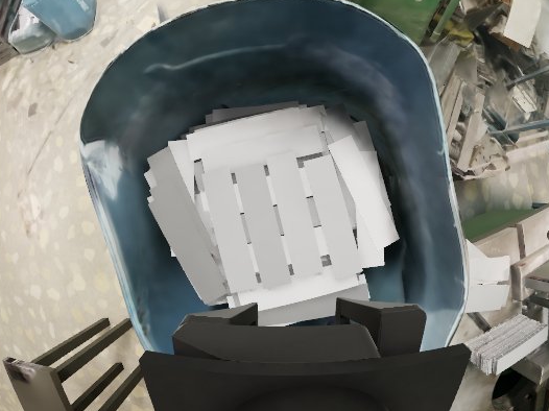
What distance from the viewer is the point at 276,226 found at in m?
0.34

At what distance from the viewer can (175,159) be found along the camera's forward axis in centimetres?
35.9

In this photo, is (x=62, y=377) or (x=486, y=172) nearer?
(x=62, y=377)

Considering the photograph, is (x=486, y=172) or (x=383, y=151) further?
(x=486, y=172)

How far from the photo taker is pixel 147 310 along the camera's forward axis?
25.5cm

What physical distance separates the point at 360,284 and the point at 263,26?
0.32 metres

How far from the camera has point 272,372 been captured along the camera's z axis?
7.0cm

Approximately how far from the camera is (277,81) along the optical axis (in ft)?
1.24

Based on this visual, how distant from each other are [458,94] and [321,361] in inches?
49.37

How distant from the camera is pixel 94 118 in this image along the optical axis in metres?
0.25

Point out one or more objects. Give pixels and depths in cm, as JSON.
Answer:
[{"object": "blue container", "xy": [52, 4], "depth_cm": 89.0}, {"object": "grey strip", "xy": [233, 266], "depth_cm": 34.2}]

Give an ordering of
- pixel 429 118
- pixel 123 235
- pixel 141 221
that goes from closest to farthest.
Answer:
1. pixel 429 118
2. pixel 123 235
3. pixel 141 221

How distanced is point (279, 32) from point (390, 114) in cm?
15.7

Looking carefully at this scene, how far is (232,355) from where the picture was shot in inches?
3.32

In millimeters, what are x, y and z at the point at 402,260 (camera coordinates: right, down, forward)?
(172, 75, 356)

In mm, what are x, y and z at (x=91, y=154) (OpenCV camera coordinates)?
(-190, -50, 251)

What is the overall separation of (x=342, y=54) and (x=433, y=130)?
135 millimetres

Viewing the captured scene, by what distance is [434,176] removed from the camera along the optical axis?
222 millimetres
